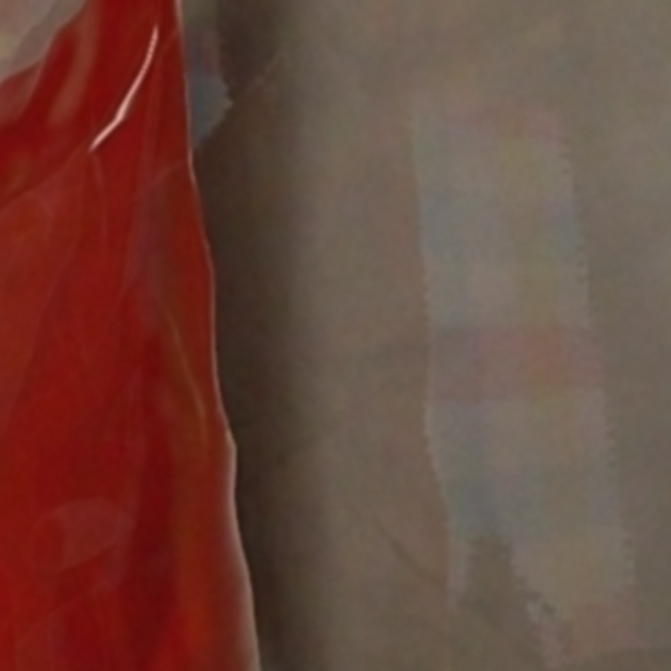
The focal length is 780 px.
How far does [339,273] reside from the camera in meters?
0.090

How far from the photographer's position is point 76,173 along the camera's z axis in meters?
0.085

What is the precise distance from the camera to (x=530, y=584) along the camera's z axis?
7.1 centimetres

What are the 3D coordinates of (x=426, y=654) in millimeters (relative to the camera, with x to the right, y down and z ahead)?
(9, 32, 81)

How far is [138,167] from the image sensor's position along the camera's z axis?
0.082 m

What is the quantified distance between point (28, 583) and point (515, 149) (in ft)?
0.214

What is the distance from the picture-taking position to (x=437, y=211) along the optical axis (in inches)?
3.08

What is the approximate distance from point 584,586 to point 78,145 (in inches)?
2.67

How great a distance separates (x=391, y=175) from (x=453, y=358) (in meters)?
0.021

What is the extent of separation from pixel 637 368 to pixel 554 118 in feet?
0.073

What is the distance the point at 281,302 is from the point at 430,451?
3.0 centimetres

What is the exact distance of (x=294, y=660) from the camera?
98 millimetres

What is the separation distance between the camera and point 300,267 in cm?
9.6

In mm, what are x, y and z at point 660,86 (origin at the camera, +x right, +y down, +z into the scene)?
(25, -19, 61)

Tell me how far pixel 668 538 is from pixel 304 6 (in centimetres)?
7.0

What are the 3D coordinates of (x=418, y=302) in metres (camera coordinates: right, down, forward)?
(0.008, -0.004, 0.081)

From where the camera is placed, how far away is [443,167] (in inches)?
3.05

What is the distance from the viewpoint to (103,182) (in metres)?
0.084
